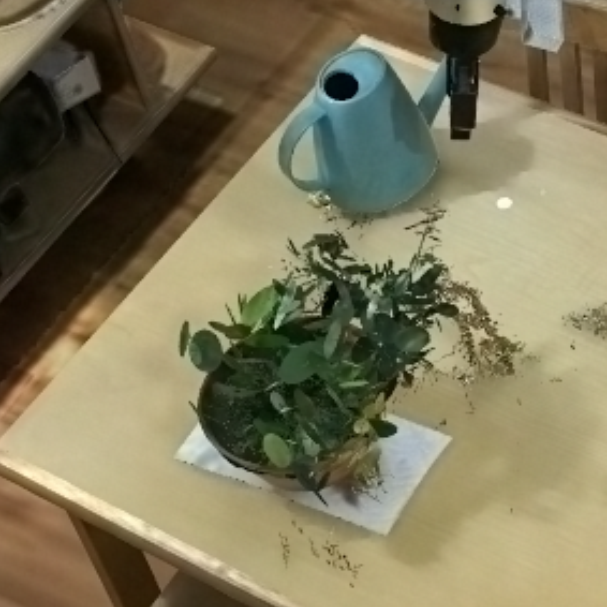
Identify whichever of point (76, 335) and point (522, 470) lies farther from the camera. The more distant is point (76, 335).
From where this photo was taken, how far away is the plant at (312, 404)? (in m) Roughly 2.58 meters.
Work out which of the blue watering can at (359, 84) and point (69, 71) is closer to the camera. The blue watering can at (359, 84) is the nearer one.
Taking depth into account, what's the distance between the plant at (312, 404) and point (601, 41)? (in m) Around 0.67 meters, point to point.
